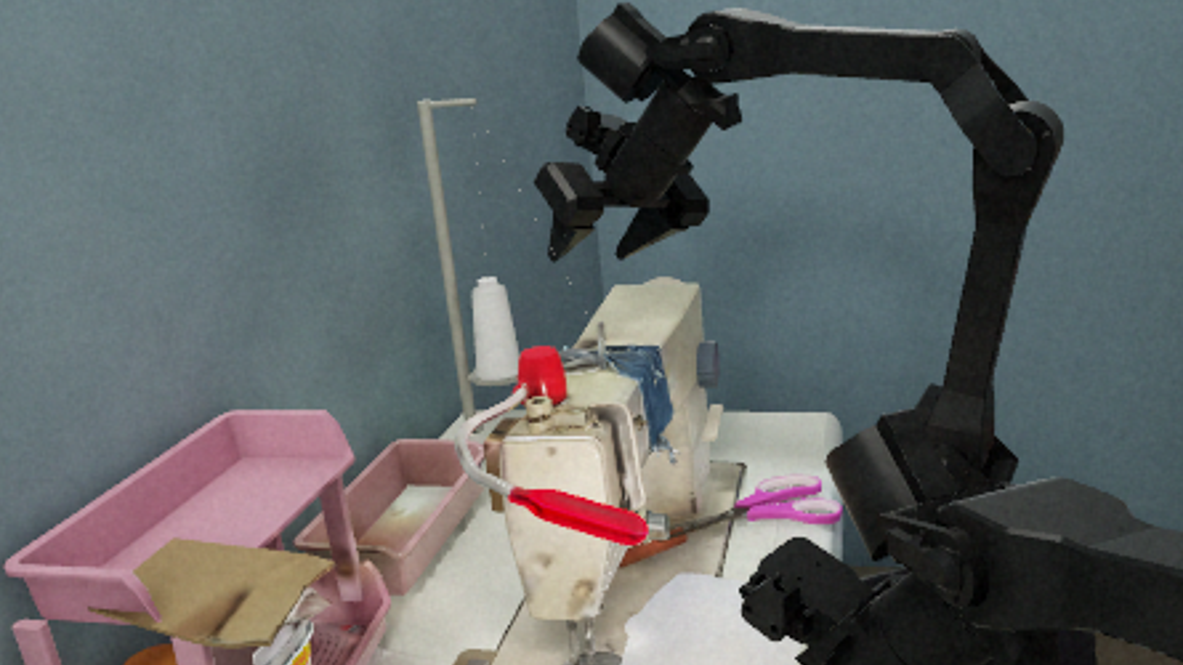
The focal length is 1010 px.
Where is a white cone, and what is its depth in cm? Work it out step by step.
Position in the image: (495, 323)
Endpoints: (491, 276), (498, 379)
Span in the image = √((498 − 491)² + (379 − 276)²) = 103 px
Actual span ≈ 12.9 cm
Depth = focal length × actual span / span in the image = 1010 × 12.9 / 103 = 126.5 cm
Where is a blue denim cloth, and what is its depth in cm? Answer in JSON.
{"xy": [652, 384], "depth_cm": 87.6}
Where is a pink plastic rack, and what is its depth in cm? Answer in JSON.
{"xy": [240, 474], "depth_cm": 84.7}
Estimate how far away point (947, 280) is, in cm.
205.4
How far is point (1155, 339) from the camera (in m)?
2.004
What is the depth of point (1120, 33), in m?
1.822
